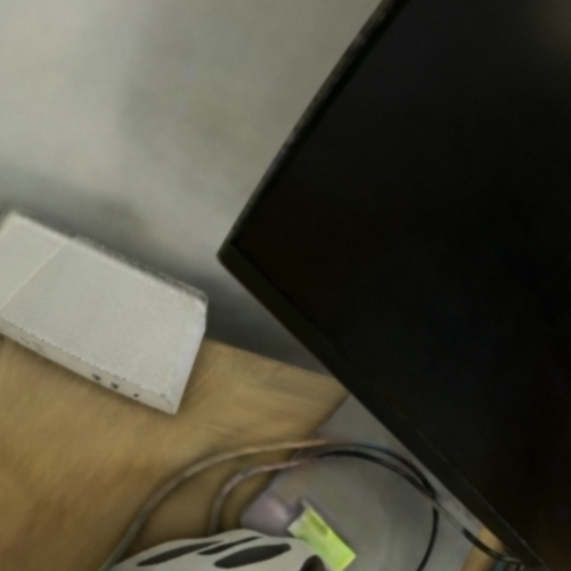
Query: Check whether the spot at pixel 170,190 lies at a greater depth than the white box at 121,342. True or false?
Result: true
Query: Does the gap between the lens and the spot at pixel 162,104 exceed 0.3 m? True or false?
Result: false
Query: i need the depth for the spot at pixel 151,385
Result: 0.213 m
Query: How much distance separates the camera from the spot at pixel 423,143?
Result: 0.081 m
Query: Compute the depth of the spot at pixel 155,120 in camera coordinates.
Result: 0.216 m
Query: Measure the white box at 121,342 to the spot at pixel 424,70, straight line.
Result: 0.215 m
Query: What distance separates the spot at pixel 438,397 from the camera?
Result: 0.120 m
